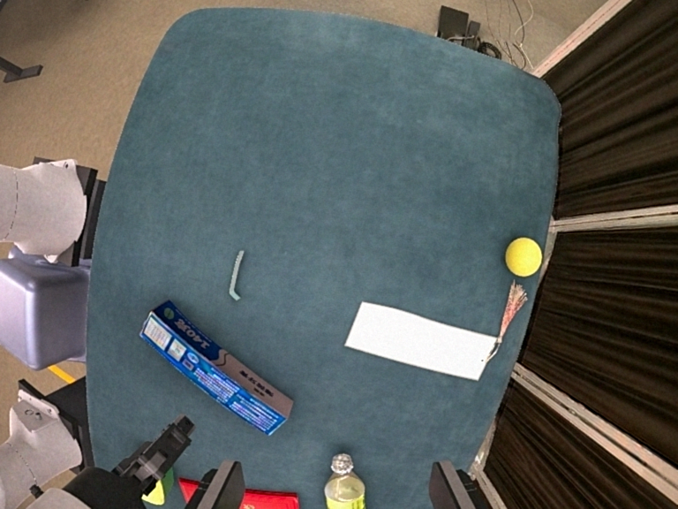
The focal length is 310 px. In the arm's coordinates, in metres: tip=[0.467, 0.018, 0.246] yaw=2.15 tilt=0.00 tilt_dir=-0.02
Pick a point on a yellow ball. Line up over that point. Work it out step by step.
Yellow ball: pixel (516, 254)
Where the gripper would land: (338, 325)
Error right in the picture ≈ 0.235 m
Error up in the picture ≈ 0.097 m
Picture right, in the arm's axes = (cos(yaw), sin(yaw)) = (cos(2.15), sin(2.15)) = (-0.547, 0.837)
Picture up, in the arm's axes = (-sin(yaw), cos(yaw)) = (-0.837, -0.547)
Move = error right × picture right + error up × picture up = 0.235 × (-0.547, 0.837) + 0.097 × (-0.837, -0.547) = (-0.210, 0.144) m
Goal = tip + move = (0.467, 0.018) + (-0.210, 0.144) = (0.257, 0.162) m
Distance to move = √((-0.210)² + 0.144²) = 0.255 m
Lined up to begin with (within 0.02 m)? 0.255 ≥ 0.02, so no
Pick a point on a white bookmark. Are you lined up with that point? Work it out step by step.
White bookmark: pixel (412, 338)
Where the gripper would land: (338, 325)
Error right in the picture ≈ 0.102 m
Error up in the picture ≈ -0.020 m
Picture right, in the arm's axes = (cos(yaw), sin(yaw)) = (cos(2.15), sin(2.15)) = (-0.547, 0.837)
Picture up, in the arm's axes = (-sin(yaw), cos(yaw)) = (-0.837, -0.547)
Move = error right × picture right + error up × picture up = 0.102 × (-0.547, 0.837) + (-0.020) × (-0.837, -0.547) = (-0.039, 0.096) m
Goal = tip + move = (0.467, 0.018) + (-0.039, 0.096) = (0.428, 0.114) m
Distance to move = √((-0.039)² + 0.096²) = 0.104 m
Lined up (within 0.02 m)? 0.104 ≥ 0.02, so no
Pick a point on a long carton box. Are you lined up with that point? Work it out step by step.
Long carton box: pixel (257, 398)
Where the gripper would land: (338, 325)
Error right in the picture ≈ -0.104 m
Error up in the picture ≈ -0.090 m
Picture right, in the arm's axes = (cos(yaw), sin(yaw)) = (cos(2.15), sin(2.15)) = (-0.547, 0.837)
Picture up, in the arm's axes = (-sin(yaw), cos(yaw)) = (-0.837, -0.547)
Move = error right × picture right + error up × picture up = -0.104 × (-0.547, 0.837) + (-0.090) × (-0.837, -0.547) = (0.132, -0.038) m
Goal = tip + move = (0.467, 0.018) + (0.132, -0.038) = (0.599, -0.020) m
Distance to move = √(0.132² + (-0.038)²) = 0.137 m
Lined up (within 0.02 m)? 0.137 ≥ 0.02, so no
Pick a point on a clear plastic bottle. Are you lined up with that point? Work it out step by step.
Clear plastic bottle: pixel (347, 483)
Where the gripper would land: (338, 325)
Error right in the picture ≈ 0.013 m
Error up in the picture ≈ -0.233 m
Picture right, in the arm's axes = (cos(yaw), sin(yaw)) = (cos(2.15), sin(2.15)) = (-0.547, 0.837)
Picture up, in the arm's axes = (-sin(yaw), cos(yaw)) = (-0.837, -0.547)
Move = error right × picture right + error up × picture up = 0.013 × (-0.547, 0.837) + (-0.233) × (-0.837, -0.547) = (0.188, 0.138) m
Goal = tip + move = (0.467, 0.018) + (0.188, 0.138) = (0.655, 0.156) m
Distance to move = √(0.188² + 0.138²) = 0.233 m
Lined up (within 0.02 m)? 0.233 ≥ 0.02, so no
